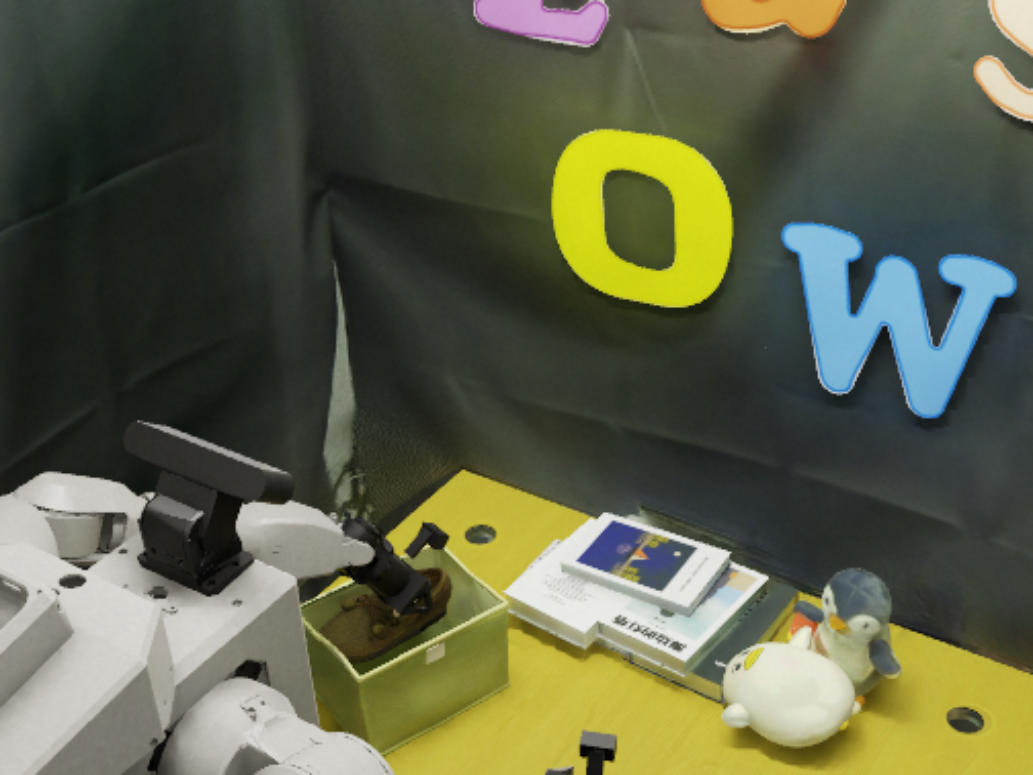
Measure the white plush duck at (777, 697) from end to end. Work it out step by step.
Actual size ≈ 18.6 cm
Opposite edges: (725, 724), (840, 667)
Size in pixels = √((840 - 725)² + (724 - 667)²) = 128 px
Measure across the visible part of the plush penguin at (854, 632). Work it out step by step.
Actual size ≈ 15.5 cm
Opposite edges: (822, 594), (892, 678)
Size in pixels = √((892 - 822)² + (678 - 594)²) = 109 px
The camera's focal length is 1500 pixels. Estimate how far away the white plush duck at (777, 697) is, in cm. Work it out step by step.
Depth = focal length × actual size / size in pixels = 1500 × 18.6 / 128 = 218.0 cm
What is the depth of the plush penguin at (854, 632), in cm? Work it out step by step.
Depth = focal length × actual size / size in pixels = 1500 × 15.5 / 109 = 213.3 cm
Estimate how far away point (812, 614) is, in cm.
226.6
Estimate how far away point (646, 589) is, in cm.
236.7
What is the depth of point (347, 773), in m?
1.275
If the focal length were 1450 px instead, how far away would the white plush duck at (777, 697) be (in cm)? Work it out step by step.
Depth = focal length × actual size / size in pixels = 1450 × 18.6 / 128 = 210.7 cm
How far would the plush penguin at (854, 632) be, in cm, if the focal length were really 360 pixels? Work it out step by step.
Depth = focal length × actual size / size in pixels = 360 × 15.5 / 109 = 51.2 cm
